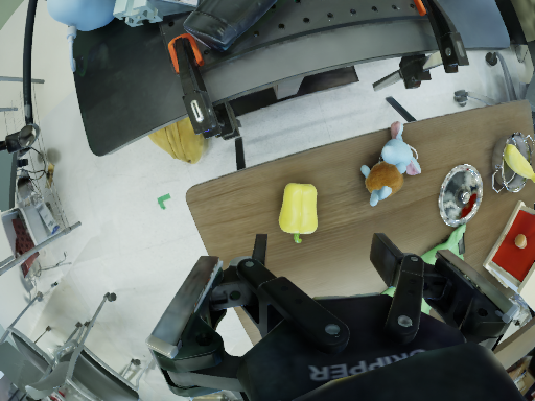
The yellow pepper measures 0.04 meters across.
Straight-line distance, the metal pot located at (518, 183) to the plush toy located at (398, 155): 0.28 meters.
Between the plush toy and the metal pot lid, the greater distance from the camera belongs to the metal pot lid.
